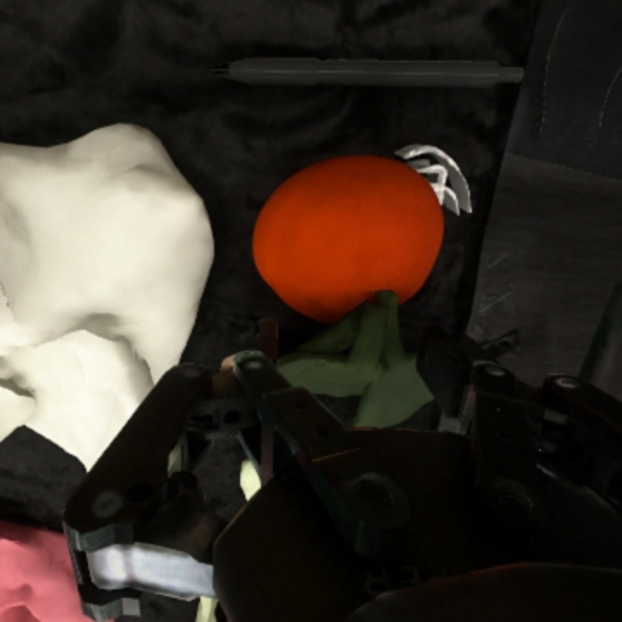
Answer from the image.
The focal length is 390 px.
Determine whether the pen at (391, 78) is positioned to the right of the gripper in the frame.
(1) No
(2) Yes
(2)
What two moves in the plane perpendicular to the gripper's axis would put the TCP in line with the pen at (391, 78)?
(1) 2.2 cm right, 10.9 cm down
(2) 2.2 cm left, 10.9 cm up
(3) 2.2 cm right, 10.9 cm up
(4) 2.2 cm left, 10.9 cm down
(3)
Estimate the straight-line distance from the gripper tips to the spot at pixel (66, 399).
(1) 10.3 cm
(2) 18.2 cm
(2)
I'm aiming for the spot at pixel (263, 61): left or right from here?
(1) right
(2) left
(2)
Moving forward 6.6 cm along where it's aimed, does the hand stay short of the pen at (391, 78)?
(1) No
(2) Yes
(1)
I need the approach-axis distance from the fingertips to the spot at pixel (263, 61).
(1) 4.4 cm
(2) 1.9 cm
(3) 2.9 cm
(1)
